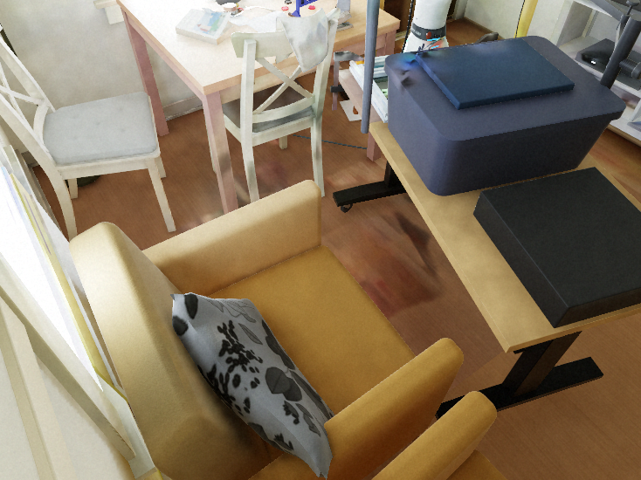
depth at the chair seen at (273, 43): 5.5 ft
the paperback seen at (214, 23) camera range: 6.4 ft
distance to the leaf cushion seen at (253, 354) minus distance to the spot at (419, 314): -3.0 ft
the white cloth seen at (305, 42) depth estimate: 5.6 ft
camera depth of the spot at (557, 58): 4.9 ft
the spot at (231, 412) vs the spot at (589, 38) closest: The spot at (231, 412)
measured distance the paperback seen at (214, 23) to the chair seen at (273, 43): 1.4 ft
